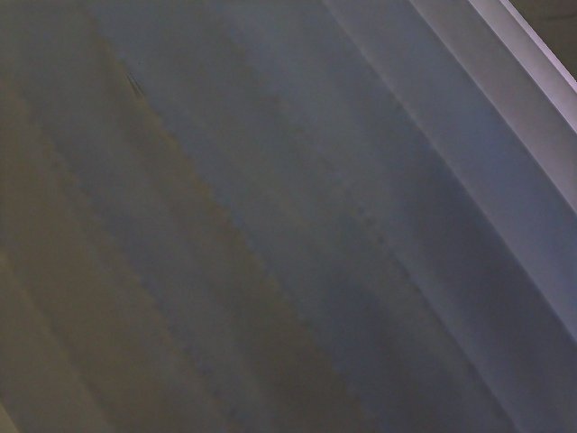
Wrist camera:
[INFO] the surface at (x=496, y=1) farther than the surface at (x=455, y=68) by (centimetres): 2.8
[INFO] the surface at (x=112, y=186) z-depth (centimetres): 11.2
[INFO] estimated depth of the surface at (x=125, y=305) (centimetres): 10.9
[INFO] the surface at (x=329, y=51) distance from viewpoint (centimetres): 11.9
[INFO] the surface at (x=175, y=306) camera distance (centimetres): 10.7
